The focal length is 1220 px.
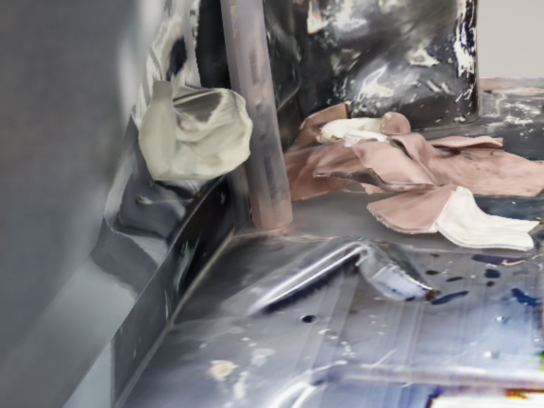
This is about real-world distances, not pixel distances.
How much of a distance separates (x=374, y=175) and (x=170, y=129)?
0.18 m

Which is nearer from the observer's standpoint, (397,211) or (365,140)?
(397,211)

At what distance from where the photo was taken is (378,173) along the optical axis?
945 mm

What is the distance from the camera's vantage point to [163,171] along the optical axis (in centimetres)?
77.9

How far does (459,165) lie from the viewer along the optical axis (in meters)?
1.02

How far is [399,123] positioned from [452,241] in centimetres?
21.3

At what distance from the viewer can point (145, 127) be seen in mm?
787

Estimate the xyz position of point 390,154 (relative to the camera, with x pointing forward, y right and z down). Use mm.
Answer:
(952, 92, -38)

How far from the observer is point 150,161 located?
0.78m

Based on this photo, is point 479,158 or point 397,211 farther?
point 479,158

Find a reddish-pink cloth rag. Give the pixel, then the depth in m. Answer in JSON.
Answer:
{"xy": [317, 161], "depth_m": 0.991}

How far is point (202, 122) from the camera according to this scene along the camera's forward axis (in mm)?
831

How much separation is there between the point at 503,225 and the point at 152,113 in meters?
0.28

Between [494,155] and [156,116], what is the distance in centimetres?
36.5

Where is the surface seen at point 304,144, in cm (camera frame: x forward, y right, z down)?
(104.9, 2.8, -5.1)

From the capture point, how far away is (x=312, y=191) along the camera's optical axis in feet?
3.17

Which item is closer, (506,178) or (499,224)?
(499,224)

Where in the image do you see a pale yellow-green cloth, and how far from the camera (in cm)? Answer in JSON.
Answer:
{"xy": [182, 121], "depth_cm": 82.1}

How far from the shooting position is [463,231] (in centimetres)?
88.5
